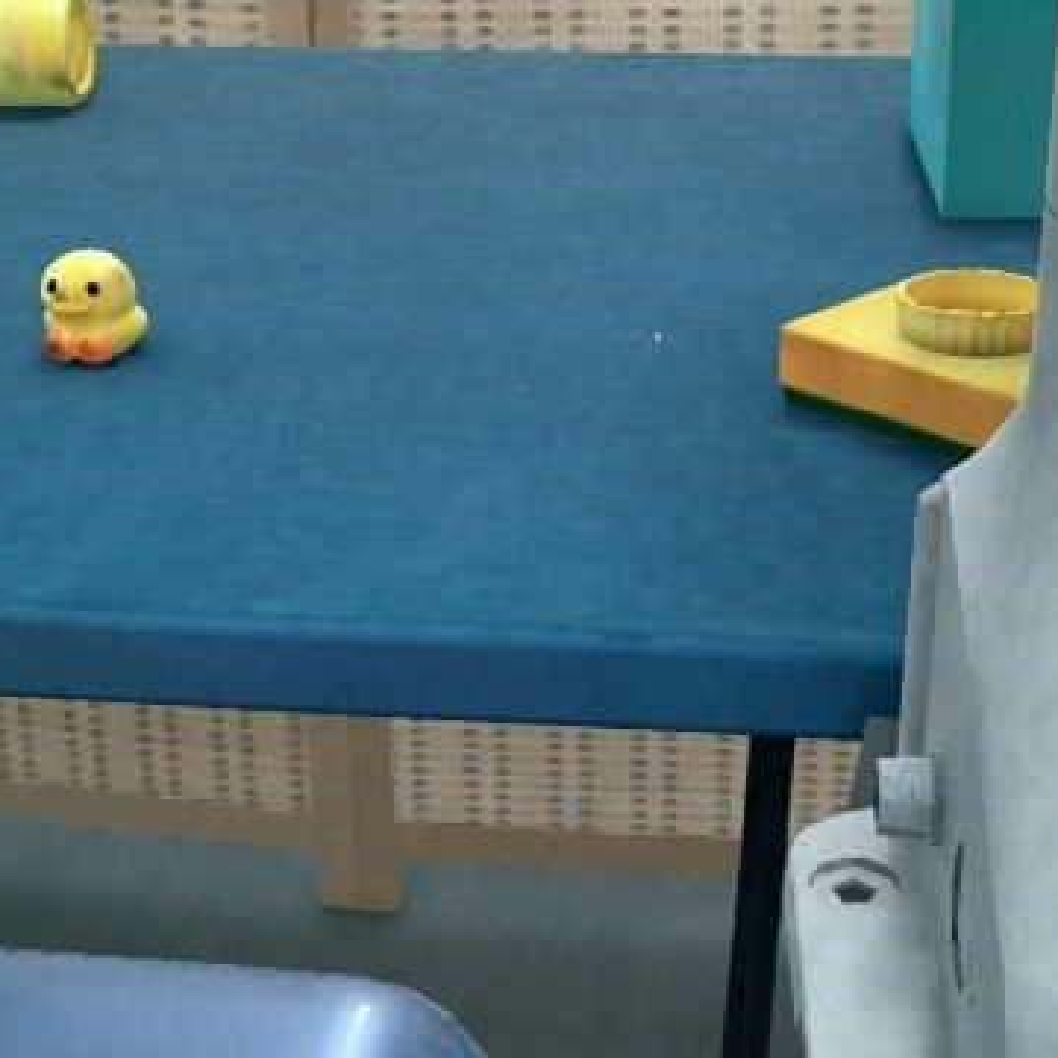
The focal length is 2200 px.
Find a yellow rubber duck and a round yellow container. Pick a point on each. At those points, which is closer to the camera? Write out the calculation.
Yellow rubber duck: pixel (74, 289), depth ≈ 73.1 cm
Round yellow container: pixel (950, 321), depth ≈ 65.7 cm
Comparison: 65.7 < 73.1
Closer to the camera: round yellow container
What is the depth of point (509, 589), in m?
0.577
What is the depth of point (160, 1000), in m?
0.364
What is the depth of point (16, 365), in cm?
74.1
